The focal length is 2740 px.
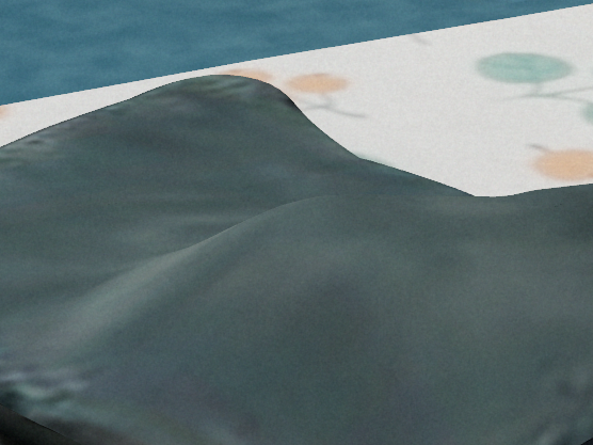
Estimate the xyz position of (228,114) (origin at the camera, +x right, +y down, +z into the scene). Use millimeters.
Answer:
(-19, -30, 754)

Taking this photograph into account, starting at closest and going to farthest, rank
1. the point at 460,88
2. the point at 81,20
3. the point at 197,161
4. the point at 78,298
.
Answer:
the point at 78,298
the point at 197,161
the point at 460,88
the point at 81,20

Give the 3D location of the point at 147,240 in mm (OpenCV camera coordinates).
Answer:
(-36, 4, 667)

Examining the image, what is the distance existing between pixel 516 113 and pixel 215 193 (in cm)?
11.7

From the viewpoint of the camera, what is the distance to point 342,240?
23.21 inches

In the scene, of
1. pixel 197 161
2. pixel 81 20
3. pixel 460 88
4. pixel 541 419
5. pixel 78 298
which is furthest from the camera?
pixel 81 20

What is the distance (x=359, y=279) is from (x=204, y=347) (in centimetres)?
3.6

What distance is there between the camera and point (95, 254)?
660mm

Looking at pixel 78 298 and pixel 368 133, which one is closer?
pixel 78 298

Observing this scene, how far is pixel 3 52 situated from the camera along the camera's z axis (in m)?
0.83

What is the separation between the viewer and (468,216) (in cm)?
60.0

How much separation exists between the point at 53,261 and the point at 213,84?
12.9cm

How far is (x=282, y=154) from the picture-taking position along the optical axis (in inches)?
28.86

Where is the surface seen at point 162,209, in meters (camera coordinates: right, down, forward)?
(-0.034, -0.003, 0.690)

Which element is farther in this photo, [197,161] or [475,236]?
[197,161]

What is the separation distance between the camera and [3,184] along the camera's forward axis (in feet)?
2.29

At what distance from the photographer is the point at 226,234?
0.62m

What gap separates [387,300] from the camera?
57.4 centimetres

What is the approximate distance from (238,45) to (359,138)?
0.290 feet

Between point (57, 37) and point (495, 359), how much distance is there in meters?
0.32

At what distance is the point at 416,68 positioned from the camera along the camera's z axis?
2.694 ft

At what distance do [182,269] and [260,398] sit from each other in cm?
5.4

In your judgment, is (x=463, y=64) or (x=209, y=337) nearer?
(x=209, y=337)
